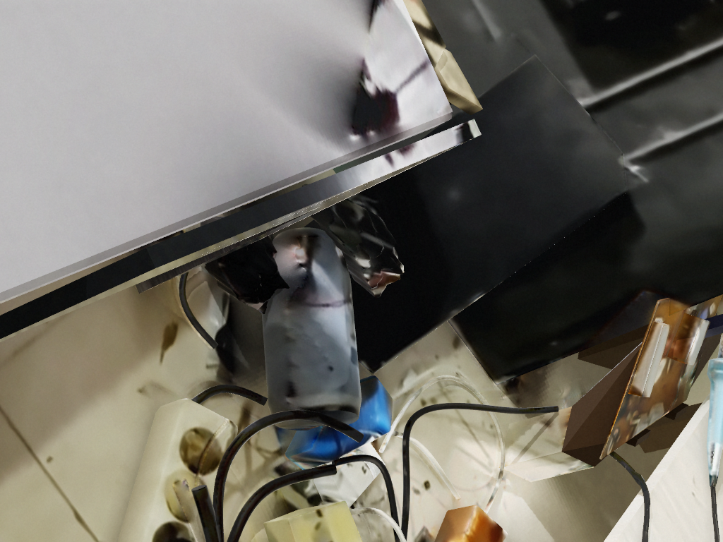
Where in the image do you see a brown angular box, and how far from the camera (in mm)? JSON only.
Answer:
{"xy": [645, 395], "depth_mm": 1390}

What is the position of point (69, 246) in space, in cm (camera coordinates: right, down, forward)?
(-15.6, -1.3, 79.4)

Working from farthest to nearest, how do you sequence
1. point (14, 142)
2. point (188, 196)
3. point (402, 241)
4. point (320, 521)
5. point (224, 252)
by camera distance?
1. point (402, 241)
2. point (320, 521)
3. point (224, 252)
4. point (188, 196)
5. point (14, 142)

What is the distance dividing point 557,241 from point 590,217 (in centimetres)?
3.8

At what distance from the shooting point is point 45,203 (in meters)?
0.792

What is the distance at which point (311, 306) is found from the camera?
50.77 inches

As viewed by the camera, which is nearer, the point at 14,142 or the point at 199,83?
the point at 14,142

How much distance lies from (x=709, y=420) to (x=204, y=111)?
2.404 ft

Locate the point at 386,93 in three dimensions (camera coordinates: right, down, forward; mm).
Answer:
(17, -118, 983)

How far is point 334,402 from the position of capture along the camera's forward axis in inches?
49.78

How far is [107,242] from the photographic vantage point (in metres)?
0.811

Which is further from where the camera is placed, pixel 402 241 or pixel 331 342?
pixel 402 241

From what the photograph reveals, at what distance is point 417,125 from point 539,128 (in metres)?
0.358

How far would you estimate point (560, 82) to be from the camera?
1313mm

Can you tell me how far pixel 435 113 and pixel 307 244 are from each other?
1.087 ft

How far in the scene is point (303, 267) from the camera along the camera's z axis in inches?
51.28

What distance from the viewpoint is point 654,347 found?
1.384 metres

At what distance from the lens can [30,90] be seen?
0.805 metres
